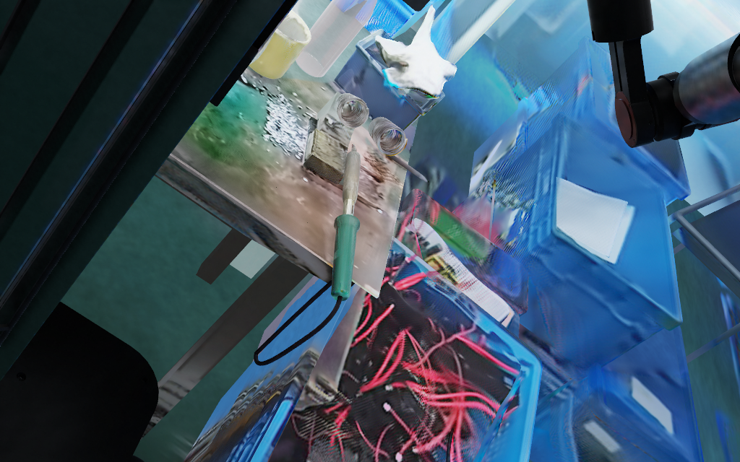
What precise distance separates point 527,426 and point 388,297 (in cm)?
30.6

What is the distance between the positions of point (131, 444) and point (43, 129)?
867mm

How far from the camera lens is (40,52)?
0.399m

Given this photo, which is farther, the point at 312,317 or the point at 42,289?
the point at 312,317

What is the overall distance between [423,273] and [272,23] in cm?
98.8

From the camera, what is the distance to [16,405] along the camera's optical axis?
1.131m

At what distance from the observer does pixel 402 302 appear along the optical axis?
1386 millimetres

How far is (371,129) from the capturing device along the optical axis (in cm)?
117.5

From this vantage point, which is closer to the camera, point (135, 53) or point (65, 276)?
point (135, 53)

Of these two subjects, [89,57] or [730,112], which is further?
[730,112]

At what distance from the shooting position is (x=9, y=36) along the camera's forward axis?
411 mm

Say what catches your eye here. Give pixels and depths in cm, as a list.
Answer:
- green handled soldering iron [347,234]: 103.4 cm
- soldering iron stand [317,157]: 111.4 cm
- white rag [430,75]: 125.3 cm

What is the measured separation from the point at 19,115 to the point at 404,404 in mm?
983

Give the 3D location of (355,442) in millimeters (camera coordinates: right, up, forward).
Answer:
(-22, -312, 1275)

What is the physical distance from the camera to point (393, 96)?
126.0 cm

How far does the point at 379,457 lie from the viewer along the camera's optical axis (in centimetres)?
129.4

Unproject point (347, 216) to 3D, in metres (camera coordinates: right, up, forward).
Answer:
(-0.027, 0.017, 1.048)

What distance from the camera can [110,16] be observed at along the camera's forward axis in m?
0.382
